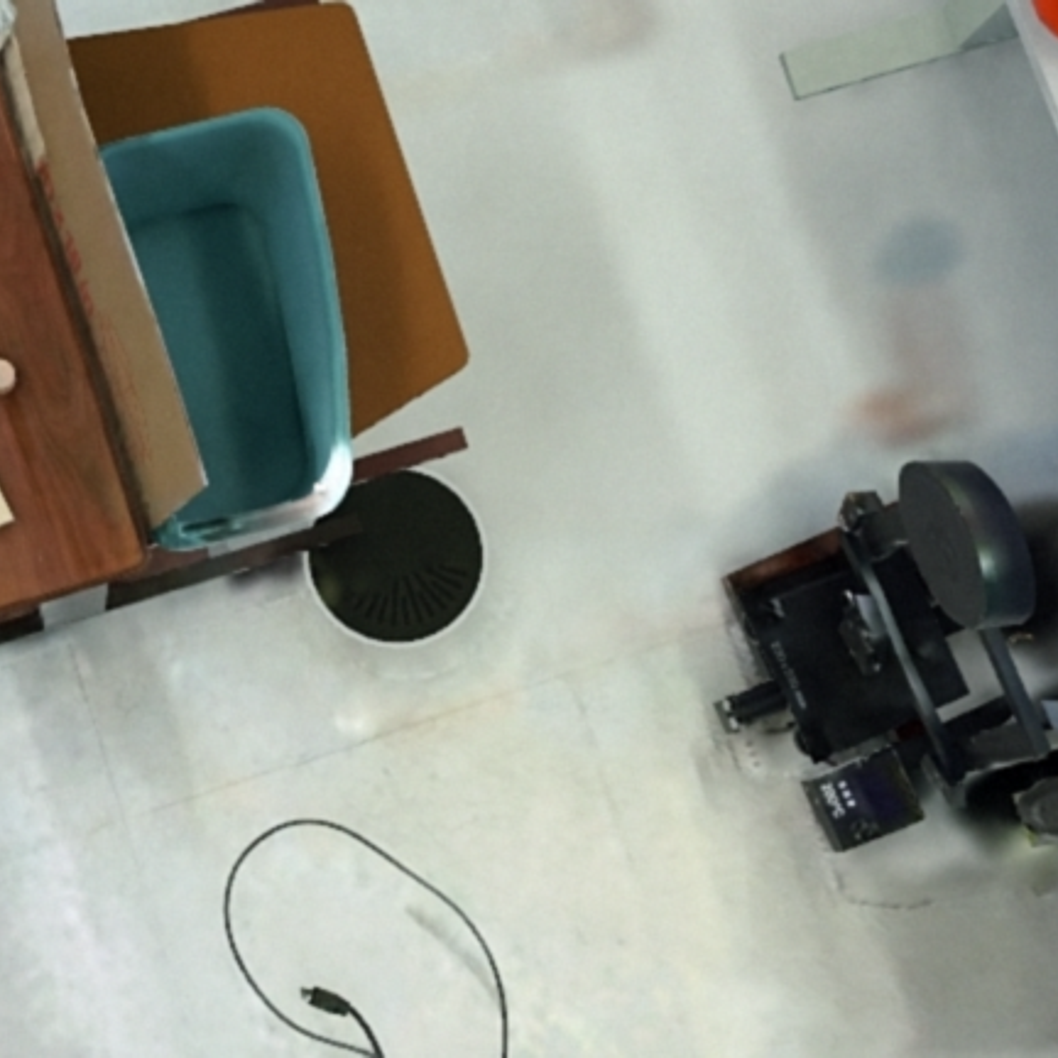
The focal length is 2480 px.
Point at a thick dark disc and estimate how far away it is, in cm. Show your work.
Position in the image: (985, 547)
Edge pixels: (940, 460), (995, 626)
Size in the image = √((995 − 940)² + (626 − 460)²) = 175 px
True size ≈ 19.0 cm
Distance from the camera = focal length × true size / size in the image = 2480 × 19.0 / 175 = 269.3 cm
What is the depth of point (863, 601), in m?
3.034
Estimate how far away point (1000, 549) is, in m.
2.606
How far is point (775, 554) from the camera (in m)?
3.238
